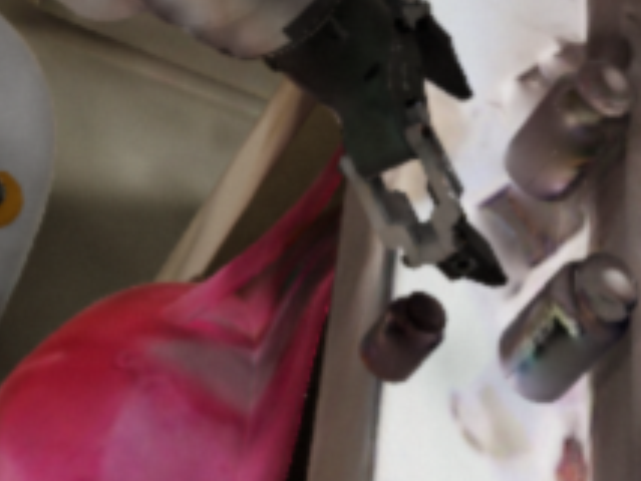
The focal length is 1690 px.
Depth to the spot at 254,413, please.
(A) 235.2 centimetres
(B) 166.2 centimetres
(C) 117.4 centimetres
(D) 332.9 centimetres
(C)
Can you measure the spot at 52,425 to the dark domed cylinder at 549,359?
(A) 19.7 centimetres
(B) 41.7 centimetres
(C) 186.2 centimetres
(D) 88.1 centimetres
(B)
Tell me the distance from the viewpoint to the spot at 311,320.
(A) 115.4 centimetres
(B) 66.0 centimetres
(A)
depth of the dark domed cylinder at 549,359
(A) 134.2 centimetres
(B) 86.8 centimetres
(B)
